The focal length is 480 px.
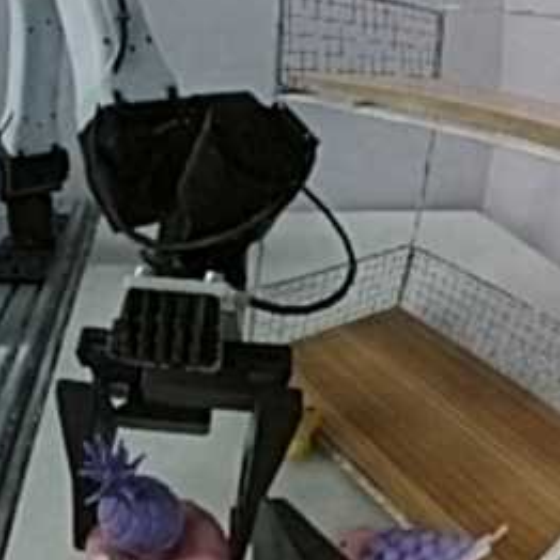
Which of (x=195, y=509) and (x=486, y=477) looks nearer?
(x=195, y=509)

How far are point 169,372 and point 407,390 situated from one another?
0.26 m

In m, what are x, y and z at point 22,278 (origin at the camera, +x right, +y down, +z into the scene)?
(-0.281, 0.003, 0.477)

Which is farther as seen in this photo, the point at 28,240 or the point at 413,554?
the point at 28,240

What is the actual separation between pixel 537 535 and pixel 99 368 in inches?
11.86

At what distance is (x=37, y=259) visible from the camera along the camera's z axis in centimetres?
52.1

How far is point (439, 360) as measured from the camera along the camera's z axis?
1.450 feet

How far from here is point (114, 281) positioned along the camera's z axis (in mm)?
549

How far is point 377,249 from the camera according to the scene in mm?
704

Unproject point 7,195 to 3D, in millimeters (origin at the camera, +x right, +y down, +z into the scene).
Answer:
(-309, -94, 481)

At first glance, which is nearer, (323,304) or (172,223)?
(323,304)

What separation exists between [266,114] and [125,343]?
15.3 cm

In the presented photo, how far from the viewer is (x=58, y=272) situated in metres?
0.52

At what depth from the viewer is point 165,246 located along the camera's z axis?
236 mm

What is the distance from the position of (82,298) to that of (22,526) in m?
0.30

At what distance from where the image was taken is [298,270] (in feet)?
2.04

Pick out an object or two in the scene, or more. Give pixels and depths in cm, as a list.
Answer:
- purple pineapple toy (146, 520): 16.0 cm

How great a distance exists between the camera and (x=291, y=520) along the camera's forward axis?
72 mm
